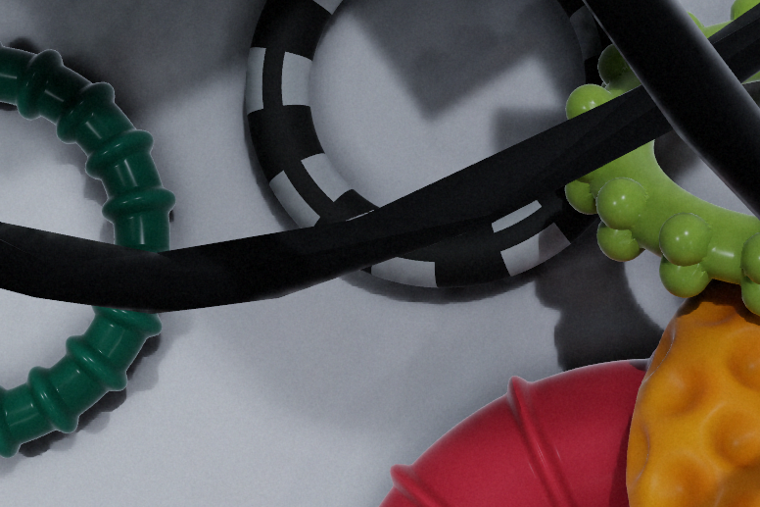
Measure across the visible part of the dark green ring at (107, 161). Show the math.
Actual span ≈ 3.6 cm
Opposite edges: (21, 50), (170, 236)
Span in pixels = √((170 − 21)² + (236 − 50)²) = 238 px
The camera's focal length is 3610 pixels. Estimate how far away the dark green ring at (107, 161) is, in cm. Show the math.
Depth = focal length × actual span ÷ span in pixels = 3610 × 3.6 ÷ 238 = 54.6 cm
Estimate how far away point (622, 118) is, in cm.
31.7
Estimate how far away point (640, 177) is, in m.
0.498
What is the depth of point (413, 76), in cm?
54.6
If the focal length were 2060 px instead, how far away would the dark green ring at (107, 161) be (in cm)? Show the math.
Depth = focal length × actual span ÷ span in pixels = 2060 × 3.6 ÷ 238 = 31.2 cm
